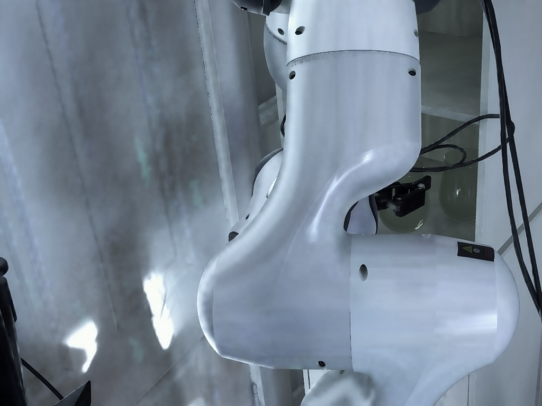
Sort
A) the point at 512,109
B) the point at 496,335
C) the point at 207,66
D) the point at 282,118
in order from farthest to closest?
the point at 207,66
the point at 282,118
the point at 512,109
the point at 496,335

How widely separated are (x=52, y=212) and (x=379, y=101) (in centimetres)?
72.3

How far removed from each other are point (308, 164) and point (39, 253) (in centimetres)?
69.5

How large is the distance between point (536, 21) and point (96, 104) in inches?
25.97

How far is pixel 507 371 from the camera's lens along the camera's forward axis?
1.50 metres

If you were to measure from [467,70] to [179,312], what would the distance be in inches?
26.79

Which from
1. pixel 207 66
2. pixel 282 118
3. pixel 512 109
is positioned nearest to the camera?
pixel 512 109

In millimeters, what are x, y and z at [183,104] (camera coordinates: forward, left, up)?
(1432, 151, 171)

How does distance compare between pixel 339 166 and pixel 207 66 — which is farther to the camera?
pixel 207 66

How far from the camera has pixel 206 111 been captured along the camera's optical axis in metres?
1.49

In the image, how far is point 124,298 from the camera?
141.1 cm

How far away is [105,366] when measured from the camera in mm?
1396

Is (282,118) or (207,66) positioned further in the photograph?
(207,66)

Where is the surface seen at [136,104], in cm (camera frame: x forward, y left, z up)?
(133.7, 21.8, 15.9)

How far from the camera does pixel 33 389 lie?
1.27m

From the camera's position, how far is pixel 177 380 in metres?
1.59

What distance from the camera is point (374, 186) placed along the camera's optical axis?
0.66 metres

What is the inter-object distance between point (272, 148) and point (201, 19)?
0.35 meters

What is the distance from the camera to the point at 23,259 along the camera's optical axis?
47.38 inches

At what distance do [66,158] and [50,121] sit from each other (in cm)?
6.7

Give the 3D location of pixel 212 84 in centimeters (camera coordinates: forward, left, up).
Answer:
(147.9, 10.4, 21.1)

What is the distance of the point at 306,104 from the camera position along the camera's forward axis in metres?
0.65

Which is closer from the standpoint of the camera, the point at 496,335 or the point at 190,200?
the point at 496,335
